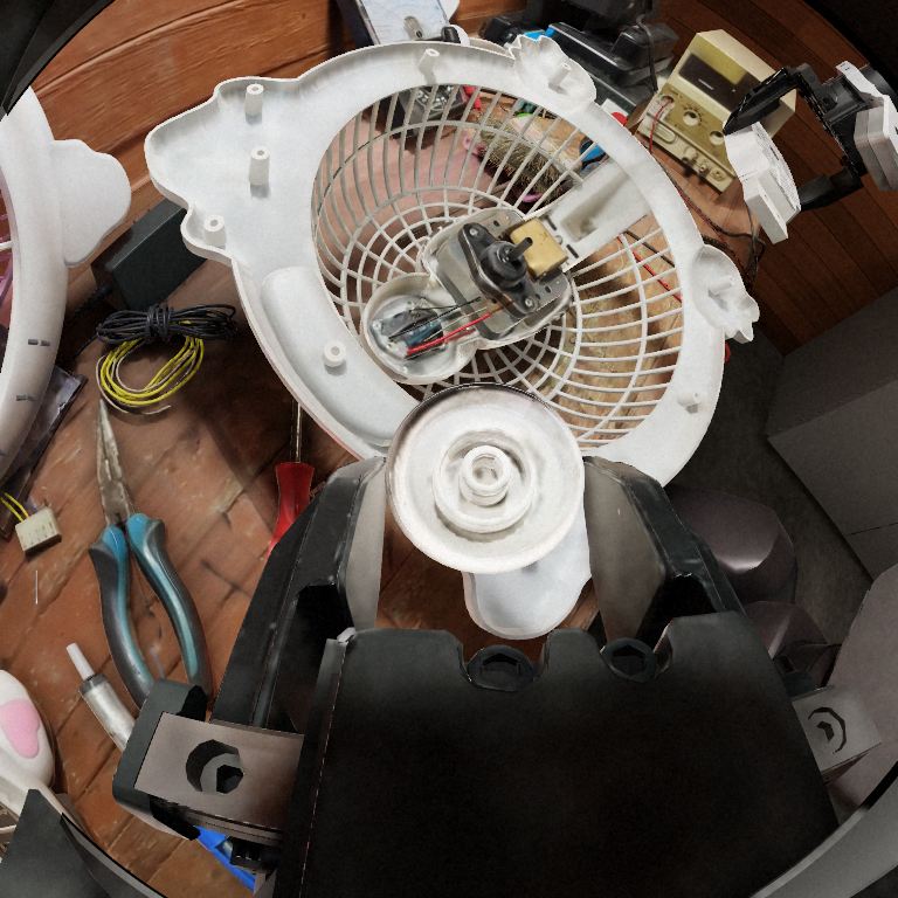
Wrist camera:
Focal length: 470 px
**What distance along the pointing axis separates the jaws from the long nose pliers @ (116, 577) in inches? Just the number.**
1.1

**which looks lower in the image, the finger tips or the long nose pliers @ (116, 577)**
the long nose pliers @ (116, 577)

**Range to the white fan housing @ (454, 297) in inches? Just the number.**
10.2

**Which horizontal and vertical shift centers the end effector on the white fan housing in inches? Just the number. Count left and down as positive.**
[0.4, -0.1]

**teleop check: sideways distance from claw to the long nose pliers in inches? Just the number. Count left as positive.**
6.9

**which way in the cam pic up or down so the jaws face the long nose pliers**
down

